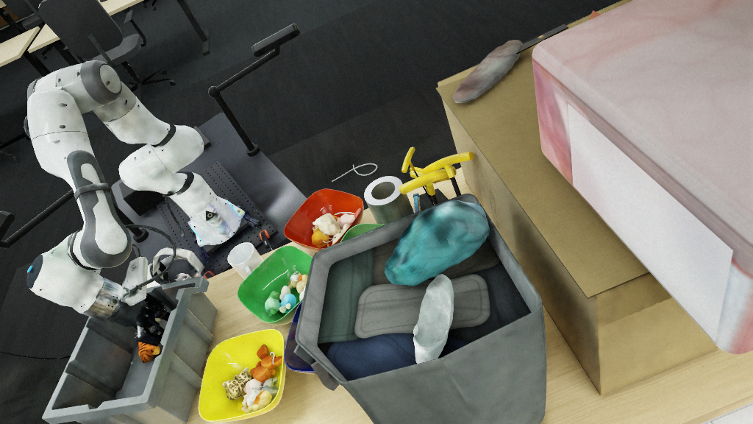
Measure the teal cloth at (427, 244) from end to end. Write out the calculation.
Actual size ≈ 19.9 cm
Opposite edges: (384, 269), (484, 212)
Size in pixels = √((484 - 384)² + (269 - 212)²) = 115 px
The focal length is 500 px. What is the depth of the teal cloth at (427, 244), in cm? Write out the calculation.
Depth = focal length × actual size / size in pixels = 500 × 19.9 / 115 = 86.5 cm
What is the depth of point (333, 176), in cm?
307.8
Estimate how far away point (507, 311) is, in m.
0.789
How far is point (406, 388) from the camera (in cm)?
75.8
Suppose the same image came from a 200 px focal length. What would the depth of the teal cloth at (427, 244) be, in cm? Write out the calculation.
Depth = focal length × actual size / size in pixels = 200 × 19.9 / 115 = 34.6 cm
